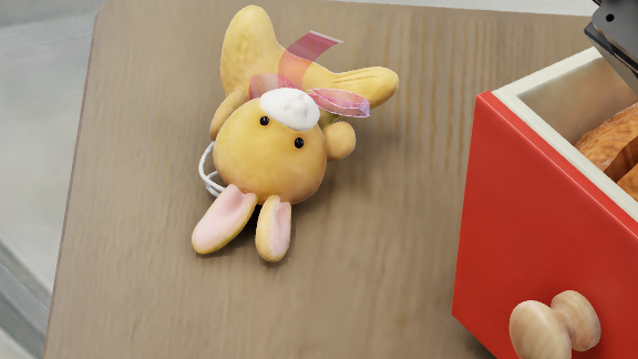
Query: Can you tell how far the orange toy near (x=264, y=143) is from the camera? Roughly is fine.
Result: 105 cm
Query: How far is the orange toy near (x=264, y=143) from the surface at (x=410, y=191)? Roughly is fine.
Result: 5 cm
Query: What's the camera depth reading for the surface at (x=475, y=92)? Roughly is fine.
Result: 111 cm
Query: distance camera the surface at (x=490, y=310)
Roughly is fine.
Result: 100 cm
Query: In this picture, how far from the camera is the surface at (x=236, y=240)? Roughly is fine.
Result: 106 cm
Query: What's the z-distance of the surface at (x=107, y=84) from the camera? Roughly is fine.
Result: 111 cm
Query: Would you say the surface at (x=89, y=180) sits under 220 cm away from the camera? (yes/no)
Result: yes
